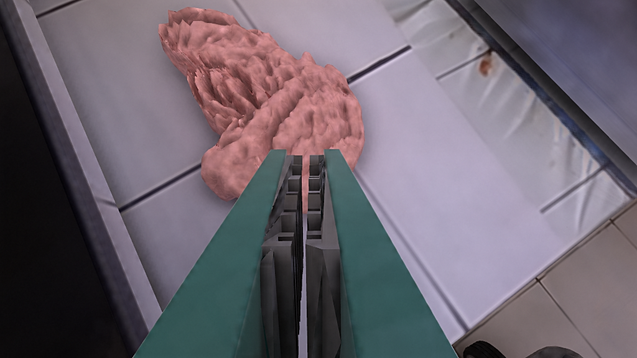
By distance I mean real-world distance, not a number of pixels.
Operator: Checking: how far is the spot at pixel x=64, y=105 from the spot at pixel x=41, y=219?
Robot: about 9.0 centimeters
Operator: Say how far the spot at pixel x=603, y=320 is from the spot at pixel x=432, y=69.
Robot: about 101.4 centimeters
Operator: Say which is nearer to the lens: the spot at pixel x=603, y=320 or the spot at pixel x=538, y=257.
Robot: the spot at pixel x=538, y=257
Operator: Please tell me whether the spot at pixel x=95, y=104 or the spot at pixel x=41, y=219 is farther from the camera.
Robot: the spot at pixel x=95, y=104
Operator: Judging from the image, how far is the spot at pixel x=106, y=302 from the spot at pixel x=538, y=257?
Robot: about 20.0 centimeters
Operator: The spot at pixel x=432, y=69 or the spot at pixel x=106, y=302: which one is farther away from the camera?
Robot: the spot at pixel x=432, y=69
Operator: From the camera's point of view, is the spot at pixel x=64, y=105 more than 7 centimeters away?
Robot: yep
